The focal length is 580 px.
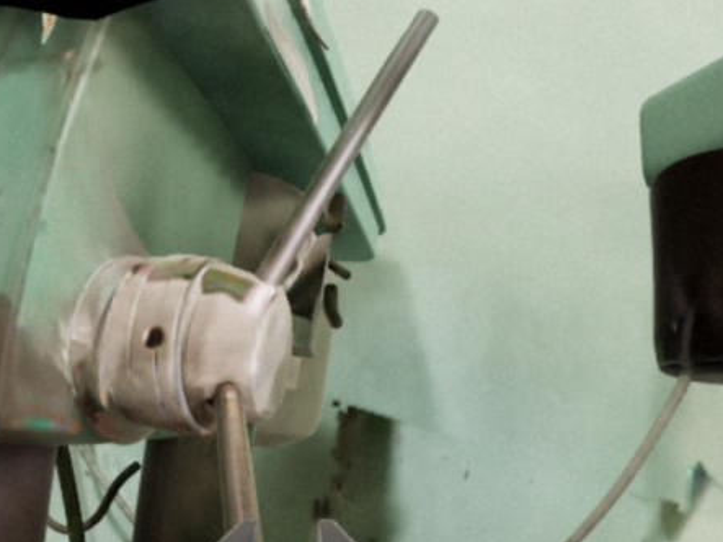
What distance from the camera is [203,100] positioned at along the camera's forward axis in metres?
0.273

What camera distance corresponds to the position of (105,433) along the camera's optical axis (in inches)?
7.49

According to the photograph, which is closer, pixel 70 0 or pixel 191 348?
pixel 70 0

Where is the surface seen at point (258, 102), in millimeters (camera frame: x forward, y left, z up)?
(277, 49, 85)

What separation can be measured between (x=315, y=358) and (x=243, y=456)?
31.3cm

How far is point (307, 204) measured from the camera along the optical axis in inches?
8.22

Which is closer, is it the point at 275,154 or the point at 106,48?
the point at 106,48

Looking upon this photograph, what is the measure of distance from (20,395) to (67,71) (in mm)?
111

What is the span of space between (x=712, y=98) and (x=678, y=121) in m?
0.038

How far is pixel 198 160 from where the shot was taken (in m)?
0.275

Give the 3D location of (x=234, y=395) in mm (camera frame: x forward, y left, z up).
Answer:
(181, 41, -40)

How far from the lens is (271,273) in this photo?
207 mm

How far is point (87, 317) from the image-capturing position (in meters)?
0.183

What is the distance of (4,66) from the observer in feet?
0.593

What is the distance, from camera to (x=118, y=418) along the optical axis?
0.631 ft

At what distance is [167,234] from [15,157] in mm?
89

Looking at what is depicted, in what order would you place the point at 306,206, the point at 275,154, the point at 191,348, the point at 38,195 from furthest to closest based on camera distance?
1. the point at 275,154
2. the point at 306,206
3. the point at 191,348
4. the point at 38,195
